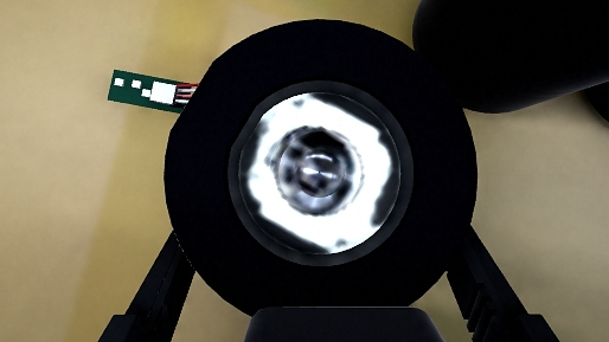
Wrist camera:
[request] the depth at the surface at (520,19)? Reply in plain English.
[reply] Relative to the camera, the surface at (520,19) sits at a depth of 11.5 cm.
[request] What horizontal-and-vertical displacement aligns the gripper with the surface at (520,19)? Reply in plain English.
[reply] To aim the arm at the surface at (520,19), jog it 6.3 cm to the right and 6.7 cm up.
